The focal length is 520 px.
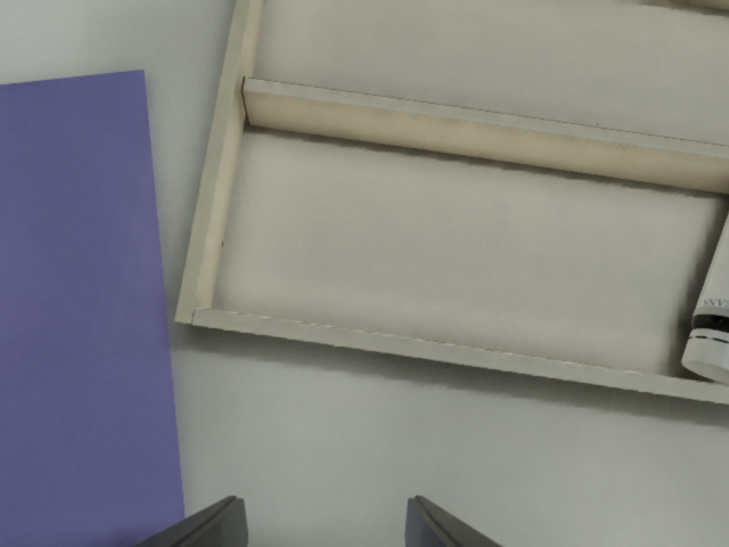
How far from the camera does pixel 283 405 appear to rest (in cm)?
19.9

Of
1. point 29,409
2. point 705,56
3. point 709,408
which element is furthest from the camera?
point 705,56

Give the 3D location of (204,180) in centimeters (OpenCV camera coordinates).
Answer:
(-5.7, -3.3, 18.4)

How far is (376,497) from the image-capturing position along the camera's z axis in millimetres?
197

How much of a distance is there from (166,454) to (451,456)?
0.352ft

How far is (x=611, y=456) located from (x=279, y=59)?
0.209m

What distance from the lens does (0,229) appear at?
0.656ft

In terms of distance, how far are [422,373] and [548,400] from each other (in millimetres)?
51

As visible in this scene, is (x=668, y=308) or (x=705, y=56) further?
(x=705, y=56)

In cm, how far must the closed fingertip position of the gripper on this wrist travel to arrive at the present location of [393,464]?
10.8

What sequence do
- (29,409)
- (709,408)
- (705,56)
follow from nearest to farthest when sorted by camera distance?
1. (29,409)
2. (709,408)
3. (705,56)

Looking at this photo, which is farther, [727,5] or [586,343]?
[727,5]

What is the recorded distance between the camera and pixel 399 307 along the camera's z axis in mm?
208

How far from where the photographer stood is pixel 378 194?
215mm

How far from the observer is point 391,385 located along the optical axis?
204 millimetres

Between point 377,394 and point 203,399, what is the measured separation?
0.220 ft

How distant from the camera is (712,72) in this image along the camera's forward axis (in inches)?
9.29

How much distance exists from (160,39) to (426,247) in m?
0.145

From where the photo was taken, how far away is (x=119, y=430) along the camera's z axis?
191 mm

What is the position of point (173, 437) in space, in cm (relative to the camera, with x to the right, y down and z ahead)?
(-7.1, 6.1, 19.2)

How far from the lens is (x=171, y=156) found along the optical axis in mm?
212

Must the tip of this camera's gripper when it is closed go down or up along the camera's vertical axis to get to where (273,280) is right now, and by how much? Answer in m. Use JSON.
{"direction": "up", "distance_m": 0.042}

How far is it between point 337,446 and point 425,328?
2.22 inches

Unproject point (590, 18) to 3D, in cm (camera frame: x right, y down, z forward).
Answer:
(10.0, -11.3, 23.6)

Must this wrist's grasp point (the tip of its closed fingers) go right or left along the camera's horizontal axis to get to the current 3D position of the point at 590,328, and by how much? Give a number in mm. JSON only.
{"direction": "right", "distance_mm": 97}

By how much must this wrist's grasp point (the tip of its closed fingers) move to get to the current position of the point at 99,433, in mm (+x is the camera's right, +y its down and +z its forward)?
(-92, 15, 94)

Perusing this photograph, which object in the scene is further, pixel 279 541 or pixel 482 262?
pixel 482 262
